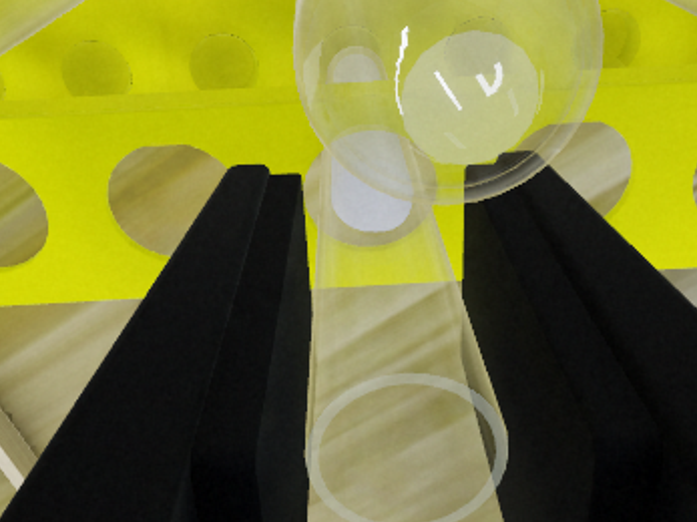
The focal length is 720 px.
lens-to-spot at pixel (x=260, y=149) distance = 112 mm
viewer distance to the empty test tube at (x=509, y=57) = 29 mm
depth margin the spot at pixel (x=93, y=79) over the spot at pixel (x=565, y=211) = 131 mm
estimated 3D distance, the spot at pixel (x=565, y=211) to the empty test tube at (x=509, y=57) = 29 mm
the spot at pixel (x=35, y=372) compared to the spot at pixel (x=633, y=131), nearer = The spot at pixel (x=633, y=131)
